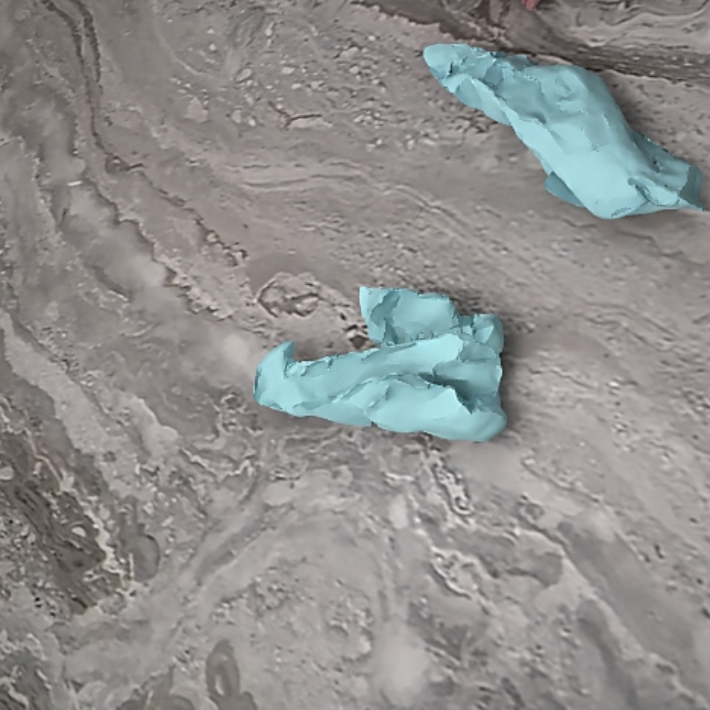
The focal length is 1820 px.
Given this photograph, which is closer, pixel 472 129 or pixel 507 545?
pixel 507 545

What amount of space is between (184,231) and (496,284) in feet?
0.363

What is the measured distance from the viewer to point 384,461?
0.555m

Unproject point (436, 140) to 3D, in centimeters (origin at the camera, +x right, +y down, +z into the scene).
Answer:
(2.7, -7.1, 59.6)

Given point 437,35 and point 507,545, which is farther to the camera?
point 437,35

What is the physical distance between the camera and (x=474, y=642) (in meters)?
0.524

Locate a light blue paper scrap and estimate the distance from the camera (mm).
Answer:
(563, 141), 560 mm

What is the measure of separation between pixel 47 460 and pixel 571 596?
0.177m

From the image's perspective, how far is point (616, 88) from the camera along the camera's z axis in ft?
1.921

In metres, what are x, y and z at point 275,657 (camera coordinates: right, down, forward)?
(-0.024, 0.090, 0.539)

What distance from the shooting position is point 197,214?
609 mm

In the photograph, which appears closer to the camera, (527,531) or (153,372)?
(527,531)

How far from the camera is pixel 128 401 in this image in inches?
23.13

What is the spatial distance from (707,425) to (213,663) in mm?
163

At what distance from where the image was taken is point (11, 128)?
0.645 meters

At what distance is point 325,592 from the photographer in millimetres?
543

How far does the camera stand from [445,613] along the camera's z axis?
0.530 meters

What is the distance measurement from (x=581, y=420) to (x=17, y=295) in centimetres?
20.0
